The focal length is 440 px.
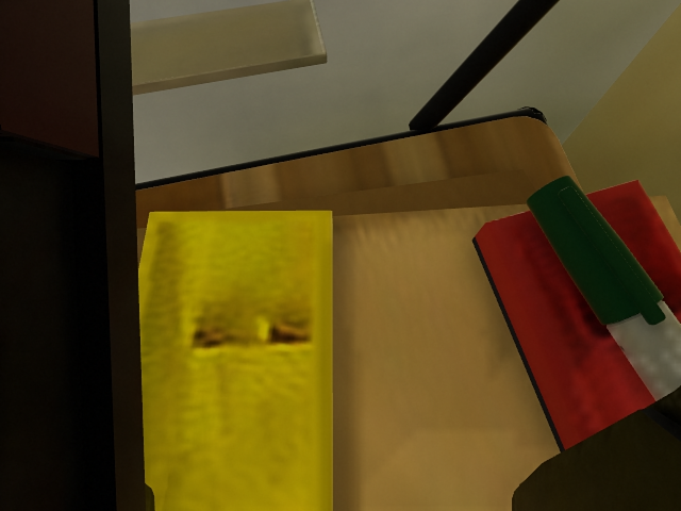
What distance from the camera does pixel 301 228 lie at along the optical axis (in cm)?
14.2

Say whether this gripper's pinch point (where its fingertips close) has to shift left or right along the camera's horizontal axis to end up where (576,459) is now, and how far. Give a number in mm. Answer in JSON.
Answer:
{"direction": "right", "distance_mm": 44}

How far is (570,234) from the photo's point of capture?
125mm

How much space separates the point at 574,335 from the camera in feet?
0.429

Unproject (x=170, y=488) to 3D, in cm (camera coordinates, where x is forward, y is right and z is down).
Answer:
(11.7, -4.5, 6.2)

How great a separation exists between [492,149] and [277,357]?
19.8 centimetres

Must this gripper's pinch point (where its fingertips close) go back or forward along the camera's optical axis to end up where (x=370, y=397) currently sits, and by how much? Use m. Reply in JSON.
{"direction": "forward", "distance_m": 0.041}

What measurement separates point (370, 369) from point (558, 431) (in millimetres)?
61

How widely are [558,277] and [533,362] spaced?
0.093 feet

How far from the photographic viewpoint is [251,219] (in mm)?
143

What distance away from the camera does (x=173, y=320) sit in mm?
132

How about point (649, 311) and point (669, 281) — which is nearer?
point (649, 311)

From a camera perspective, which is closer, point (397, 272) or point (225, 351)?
point (225, 351)

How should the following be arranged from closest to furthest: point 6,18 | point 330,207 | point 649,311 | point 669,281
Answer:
point 6,18 → point 649,311 → point 669,281 → point 330,207

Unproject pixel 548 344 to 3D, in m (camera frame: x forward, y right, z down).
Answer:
(0.131, 0.062, 0.027)

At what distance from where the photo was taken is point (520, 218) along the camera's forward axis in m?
0.144

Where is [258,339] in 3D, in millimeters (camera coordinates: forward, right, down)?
(130, -25, 25)

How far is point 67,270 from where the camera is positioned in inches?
0.77

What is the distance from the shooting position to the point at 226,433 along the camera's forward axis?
0.398ft

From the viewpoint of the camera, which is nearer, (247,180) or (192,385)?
(192,385)

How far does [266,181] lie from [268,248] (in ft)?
0.408

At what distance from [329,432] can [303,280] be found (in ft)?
0.147

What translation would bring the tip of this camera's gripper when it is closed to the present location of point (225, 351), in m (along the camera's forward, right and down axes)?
(0.023, -0.031, -0.026)

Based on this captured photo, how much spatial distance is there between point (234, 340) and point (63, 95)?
11.9 cm

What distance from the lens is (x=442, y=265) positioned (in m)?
0.163

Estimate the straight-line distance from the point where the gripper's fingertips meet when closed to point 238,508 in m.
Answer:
0.029

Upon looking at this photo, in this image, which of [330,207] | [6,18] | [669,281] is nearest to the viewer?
[6,18]
